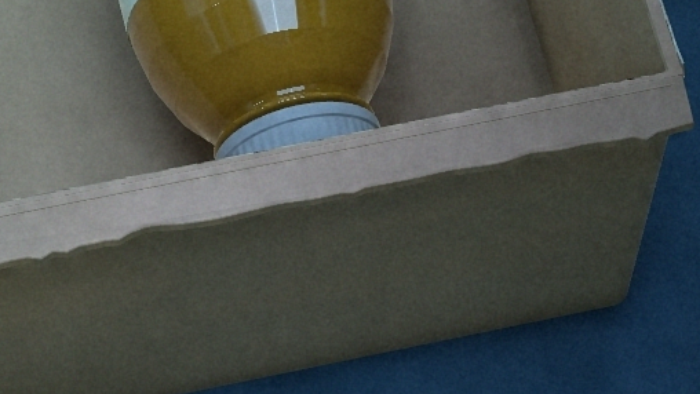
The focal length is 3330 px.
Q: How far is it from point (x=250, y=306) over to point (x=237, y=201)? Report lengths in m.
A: 0.068
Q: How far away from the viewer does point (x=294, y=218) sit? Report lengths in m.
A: 0.750
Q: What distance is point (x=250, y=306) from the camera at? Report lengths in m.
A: 0.786
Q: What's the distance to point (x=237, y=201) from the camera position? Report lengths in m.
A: 0.722
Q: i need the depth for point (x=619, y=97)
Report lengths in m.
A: 0.735
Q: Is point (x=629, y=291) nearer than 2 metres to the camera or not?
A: yes
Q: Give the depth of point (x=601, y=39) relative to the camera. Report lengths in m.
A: 0.795
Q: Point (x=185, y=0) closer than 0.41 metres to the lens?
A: no
